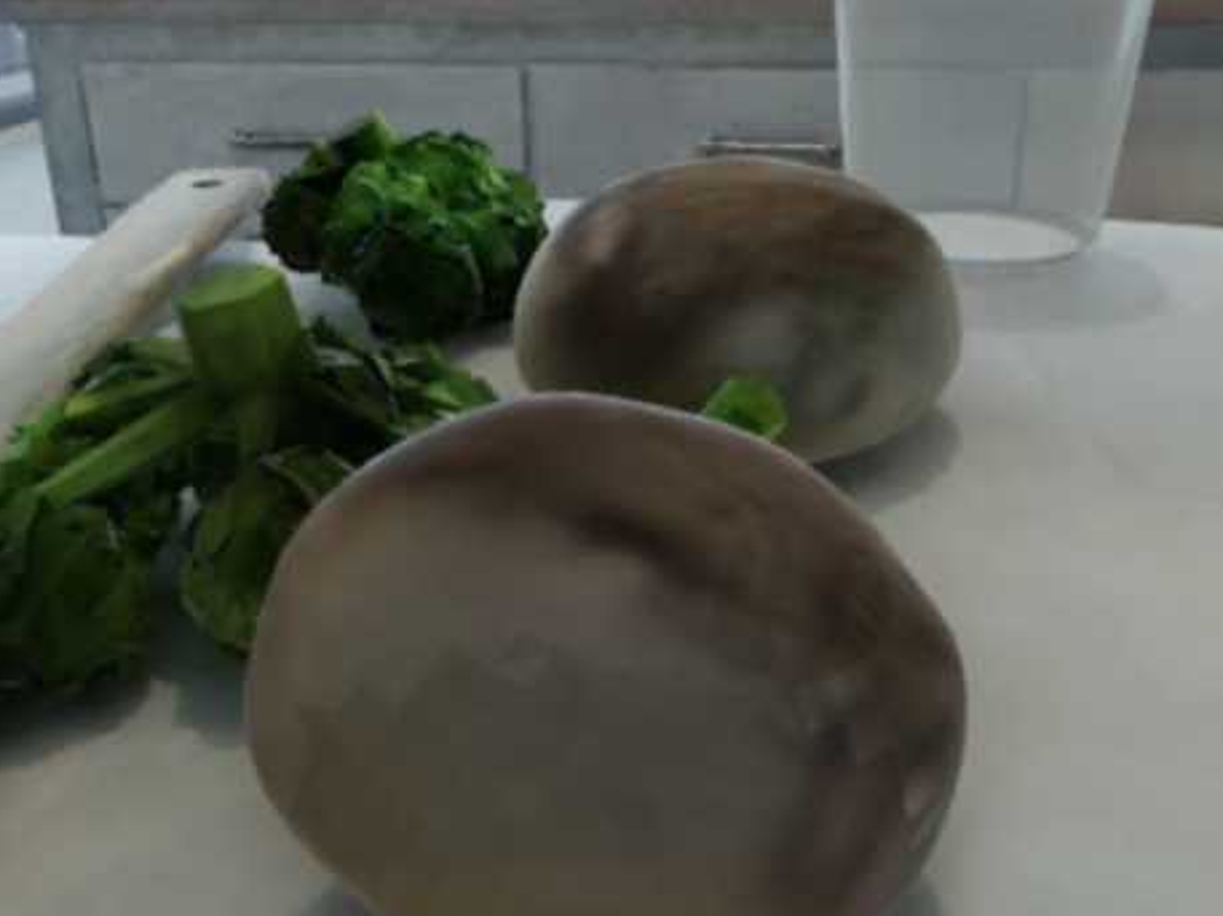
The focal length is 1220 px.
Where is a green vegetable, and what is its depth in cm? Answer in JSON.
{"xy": [429, 234], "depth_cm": 21.0}
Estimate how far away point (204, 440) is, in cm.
13.1
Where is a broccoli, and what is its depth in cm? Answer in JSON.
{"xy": [255, 429], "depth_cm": 12.5}
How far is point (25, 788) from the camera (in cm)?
11.0
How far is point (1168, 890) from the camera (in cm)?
9.7
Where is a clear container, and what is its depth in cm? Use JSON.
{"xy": [964, 135], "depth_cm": 23.7}
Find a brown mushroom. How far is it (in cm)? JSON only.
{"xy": [721, 815], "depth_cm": 7.1}
